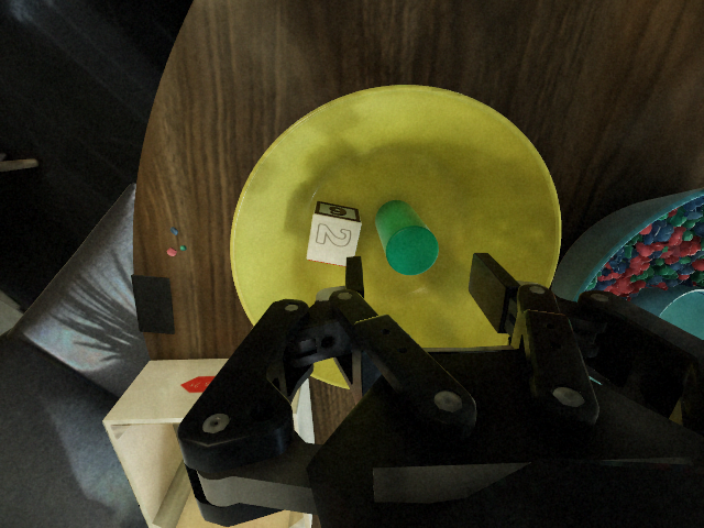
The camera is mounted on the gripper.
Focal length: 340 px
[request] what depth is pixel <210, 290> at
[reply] Depth: 26.1 cm.
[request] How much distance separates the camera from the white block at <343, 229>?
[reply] It's roughly 20.6 cm from the lens.
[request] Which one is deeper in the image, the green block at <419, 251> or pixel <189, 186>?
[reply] Pixel <189, 186> is farther.
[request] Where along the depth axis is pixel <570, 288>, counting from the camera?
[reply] 20.8 cm, roughly.
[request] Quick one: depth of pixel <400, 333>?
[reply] Roughly 9.3 cm from the viewpoint.
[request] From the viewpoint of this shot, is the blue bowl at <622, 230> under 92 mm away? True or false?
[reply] false
